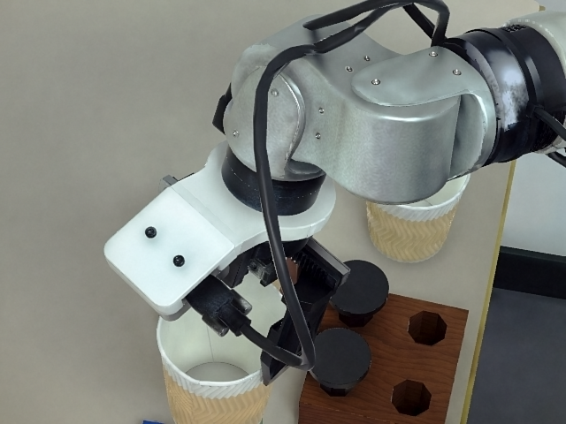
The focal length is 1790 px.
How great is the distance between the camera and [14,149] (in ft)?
4.202

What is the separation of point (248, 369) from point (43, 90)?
0.375 metres

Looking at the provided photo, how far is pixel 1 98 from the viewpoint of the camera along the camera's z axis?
130.5 cm

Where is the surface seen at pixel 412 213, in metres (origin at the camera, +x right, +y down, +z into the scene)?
(0.084, 0.001, 1.163)

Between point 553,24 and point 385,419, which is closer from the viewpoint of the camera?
point 553,24

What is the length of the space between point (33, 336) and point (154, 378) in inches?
3.47

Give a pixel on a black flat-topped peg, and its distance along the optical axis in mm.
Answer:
(352, 358), 1110 mm

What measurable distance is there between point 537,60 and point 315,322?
0.182 meters

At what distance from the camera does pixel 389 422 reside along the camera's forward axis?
1.125 metres

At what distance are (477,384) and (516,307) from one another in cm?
11.5

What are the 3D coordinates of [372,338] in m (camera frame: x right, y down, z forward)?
(0.058, 0.082, 1.156)

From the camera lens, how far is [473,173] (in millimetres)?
1273

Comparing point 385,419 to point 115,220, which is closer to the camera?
point 385,419

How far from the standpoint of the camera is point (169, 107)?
1.302 meters

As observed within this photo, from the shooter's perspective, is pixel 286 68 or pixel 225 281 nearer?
pixel 286 68

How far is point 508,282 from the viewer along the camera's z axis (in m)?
2.105

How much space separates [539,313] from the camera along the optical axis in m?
2.104

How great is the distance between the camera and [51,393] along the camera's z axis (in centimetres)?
117.6
